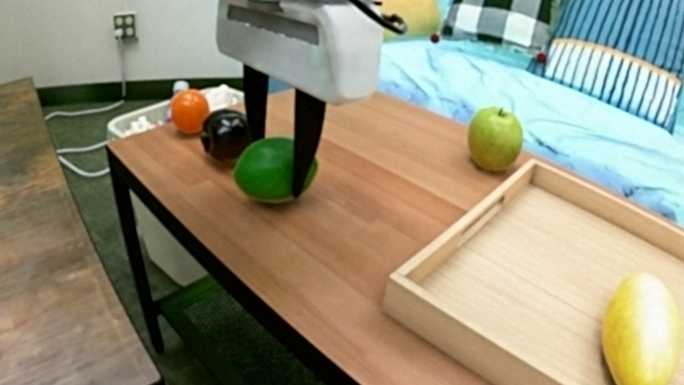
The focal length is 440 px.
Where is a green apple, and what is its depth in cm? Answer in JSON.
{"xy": [492, 125], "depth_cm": 48.7}
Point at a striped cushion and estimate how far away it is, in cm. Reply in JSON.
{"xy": [618, 62], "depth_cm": 93.7}
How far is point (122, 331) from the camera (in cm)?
16.6
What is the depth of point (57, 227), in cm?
21.9
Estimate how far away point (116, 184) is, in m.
0.56
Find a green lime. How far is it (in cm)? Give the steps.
Pixel: (260, 171)
Endpoints: (263, 200), (264, 138)
Apparent size = sqrt((264 - 263)^2 + (200 - 138)^2) = 62 px
Real size ≈ 5.8 cm
Depth = focal length * real size / apparent size = 440 * 5.8 / 62 = 41.2 cm
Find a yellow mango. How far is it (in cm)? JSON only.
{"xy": [648, 350], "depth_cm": 21.1}
